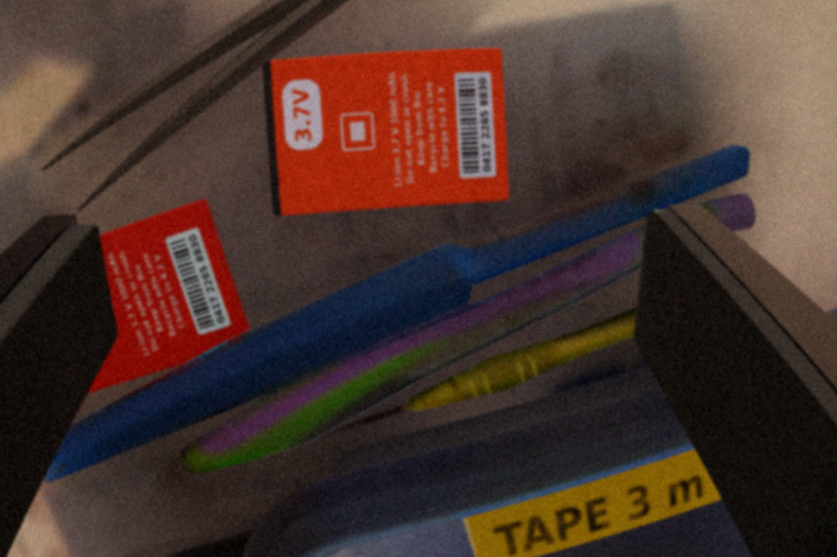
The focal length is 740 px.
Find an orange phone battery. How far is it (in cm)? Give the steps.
Pixel: (437, 107)
Edges: (267, 138), (505, 121)
Size in pixels = √((505 − 267)² + (138 − 121)²) = 239 px
Actual size ≈ 5.2 cm
Depth = focal length × actual size / size in pixels = 740 × 5.2 / 239 = 16.1 cm
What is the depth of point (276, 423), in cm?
15.9
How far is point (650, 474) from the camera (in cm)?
14.8
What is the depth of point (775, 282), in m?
0.06
